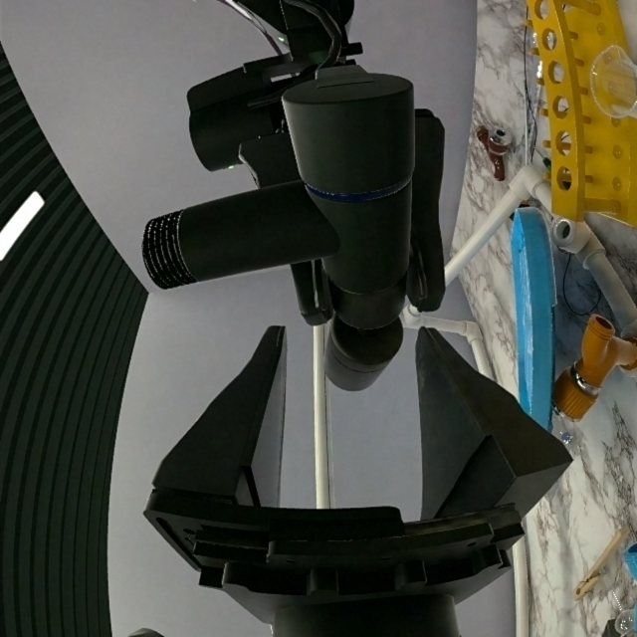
- nearer the camera? the black faucet near x=361, y=149 or the spot at pixel x=513, y=412
Answer in JSON.
- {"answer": "black faucet near x=361, y=149"}
- What's the depth to the orange faucet near x=573, y=402? In inches, please. Answer in JSON.
- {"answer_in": 7}
- Depth-wise, how much farther is the brown faucet near x=497, y=137 than the clear container near x=602, y=98? In inches, please. Answer in JSON.
- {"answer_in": 9}
